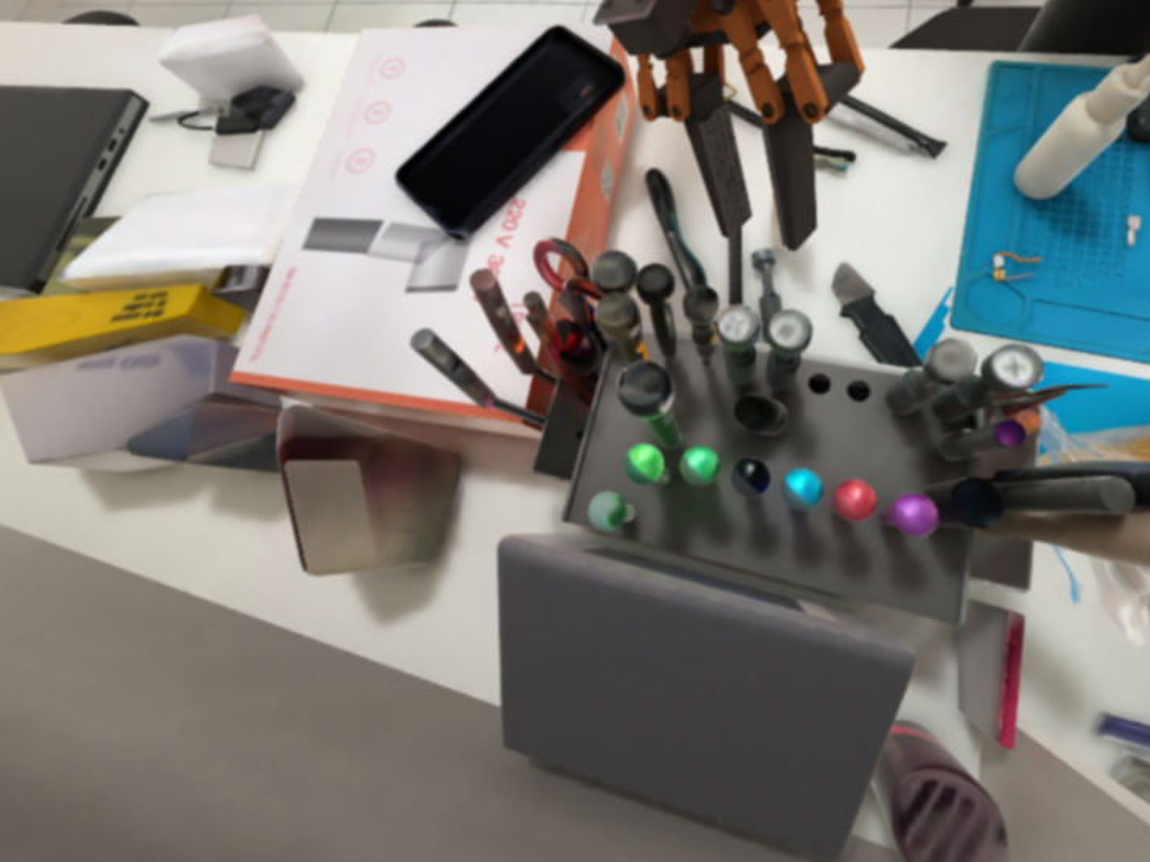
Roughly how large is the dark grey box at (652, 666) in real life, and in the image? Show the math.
Real size: about 16.0 cm
Edge pixels: (498, 614), (884, 746)
Size in pixels = sqrt((884 - 498)^2 + (746 - 614)^2) = 408 px
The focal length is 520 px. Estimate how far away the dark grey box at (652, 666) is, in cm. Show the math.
Distance from the camera = focal length * real size / size in pixels = 520 * 16.0 / 408 = 20.4 cm
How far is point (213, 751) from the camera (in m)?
0.227
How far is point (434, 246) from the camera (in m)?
0.355
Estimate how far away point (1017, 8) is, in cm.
83.9
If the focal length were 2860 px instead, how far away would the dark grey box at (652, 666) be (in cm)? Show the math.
Distance from the camera = focal length * real size / size in pixels = 2860 * 16.0 / 408 = 112.2 cm
